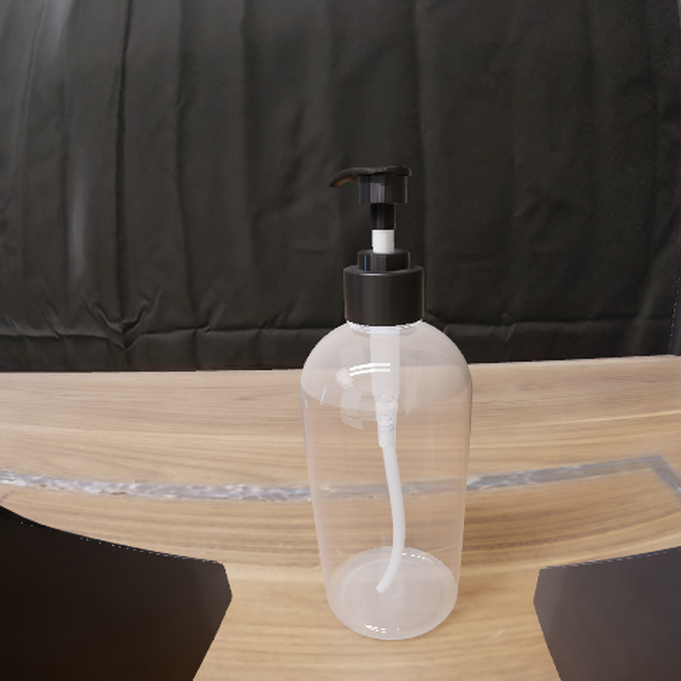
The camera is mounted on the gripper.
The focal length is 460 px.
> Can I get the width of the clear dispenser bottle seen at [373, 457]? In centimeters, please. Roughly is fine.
Approx. 6 cm
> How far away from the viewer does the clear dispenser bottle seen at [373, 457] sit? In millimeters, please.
Approx. 156 mm
